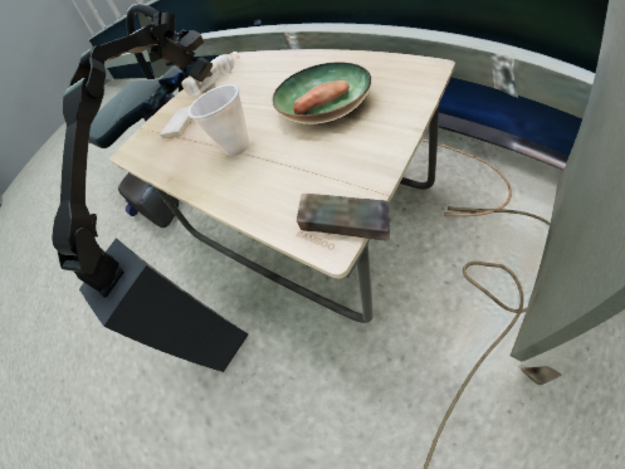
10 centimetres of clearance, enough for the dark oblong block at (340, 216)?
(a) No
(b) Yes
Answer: b
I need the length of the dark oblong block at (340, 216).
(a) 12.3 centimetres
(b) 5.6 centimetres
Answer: a
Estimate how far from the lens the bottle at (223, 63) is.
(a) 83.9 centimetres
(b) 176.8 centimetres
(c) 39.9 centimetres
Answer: a
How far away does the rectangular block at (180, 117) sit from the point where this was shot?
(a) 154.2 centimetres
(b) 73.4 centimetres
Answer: b
